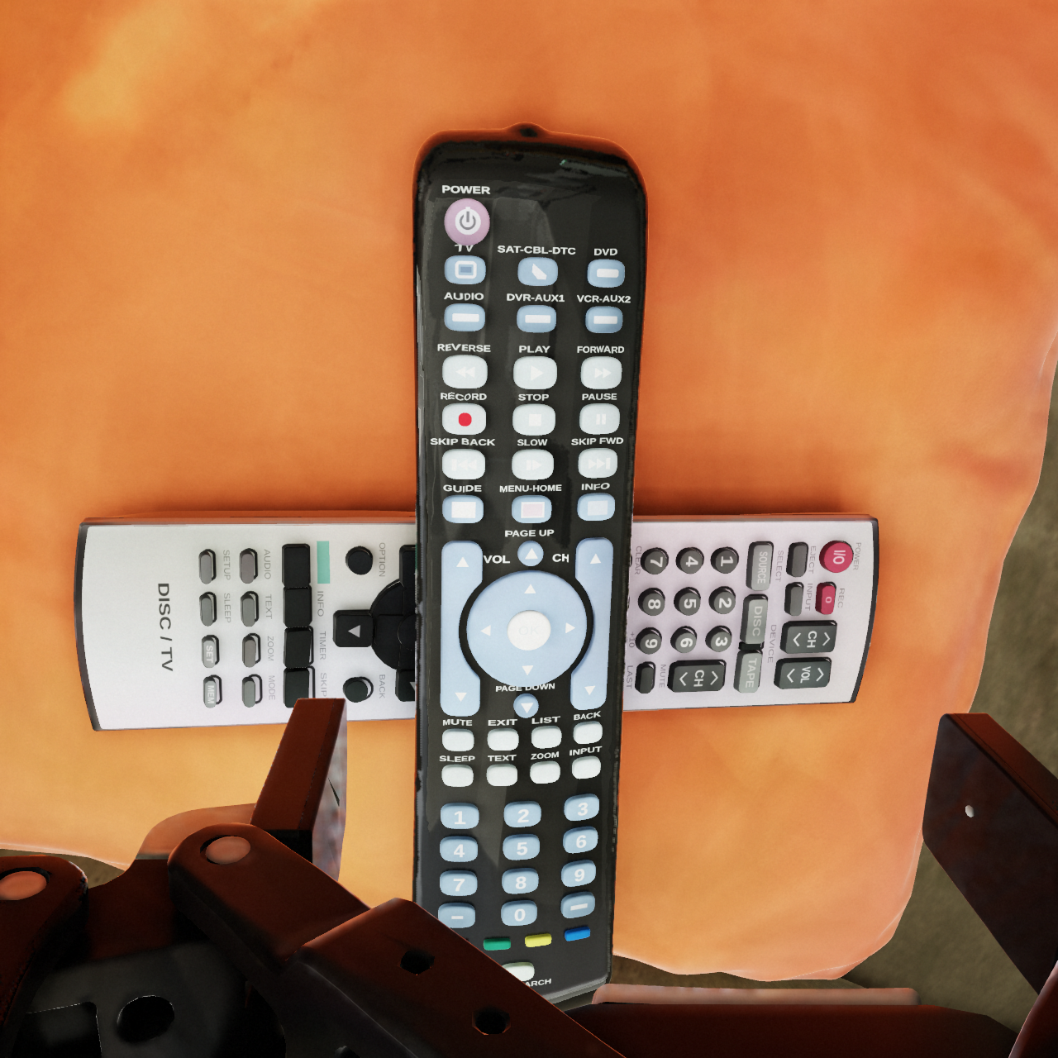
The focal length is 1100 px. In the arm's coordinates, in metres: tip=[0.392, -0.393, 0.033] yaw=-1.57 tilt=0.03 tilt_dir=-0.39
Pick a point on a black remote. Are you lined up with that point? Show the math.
Black remote: at (517, 444)
Going straight down, the gripper lands at: (579, 594)
Gap right in the picture ≈ -0.015 m
Gap up in the picture ≈ 0.033 m
Picture right, in the arm's axes = (cos(yaw), sin(yaw)) = (cos(-1.57), sin(-1.57)) = (0.001, -1.000)
Picture up, in the arm's axes = (-sin(yaw), cos(yaw)) = (1.000, 0.001)
Move = gap right * picture right + gap up * picture up = -0.015 * (0.001, -1.000) + 0.033 * (1.000, 0.001) = (0.033, 0.015) m
Target = tip + move = (0.392, -0.393) + (0.033, 0.015) = (0.425, -0.378) m
Length of the move = sqrt(0.033^2 + 0.015^2) = 0.036 m
Lined up (within 0.02 m)? 0.036 >= 0.02, so no
